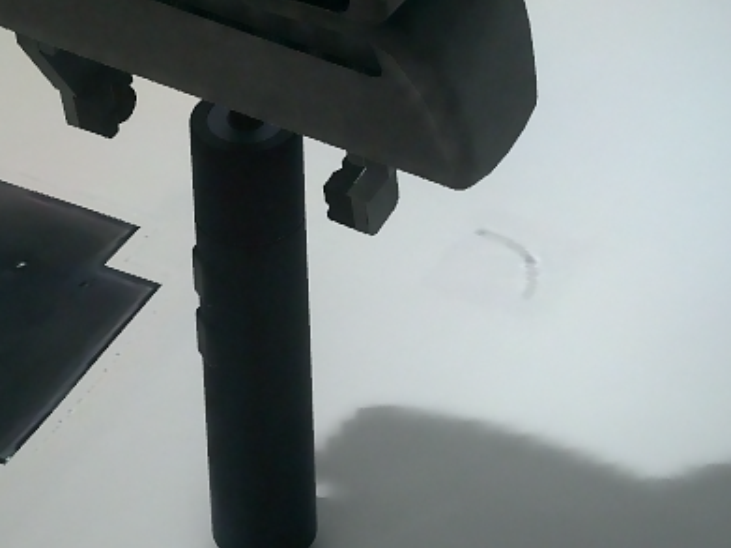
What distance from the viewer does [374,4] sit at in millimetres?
1295

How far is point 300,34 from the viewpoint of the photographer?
4.433 feet

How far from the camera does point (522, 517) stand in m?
1.565

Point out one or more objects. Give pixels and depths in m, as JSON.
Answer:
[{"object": "black cylinder", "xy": [275, 524], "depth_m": 1.535}]

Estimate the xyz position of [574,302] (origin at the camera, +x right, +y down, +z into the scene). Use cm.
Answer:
(7.1, 1.0, 164.5)

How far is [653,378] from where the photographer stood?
5.297 feet

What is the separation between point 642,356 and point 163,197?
18.6cm

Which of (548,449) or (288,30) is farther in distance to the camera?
(548,449)

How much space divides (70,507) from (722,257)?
0.819 feet

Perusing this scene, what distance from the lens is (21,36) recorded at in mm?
1434

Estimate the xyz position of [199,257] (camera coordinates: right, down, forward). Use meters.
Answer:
(-0.051, -0.005, 1.472)

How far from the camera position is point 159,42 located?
138.5 cm

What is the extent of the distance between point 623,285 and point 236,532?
18.8cm

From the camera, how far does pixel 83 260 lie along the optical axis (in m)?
1.667

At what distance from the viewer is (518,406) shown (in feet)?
5.267

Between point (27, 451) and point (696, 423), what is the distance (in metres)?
0.221

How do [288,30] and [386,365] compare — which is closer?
[288,30]

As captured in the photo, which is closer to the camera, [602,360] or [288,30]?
[288,30]
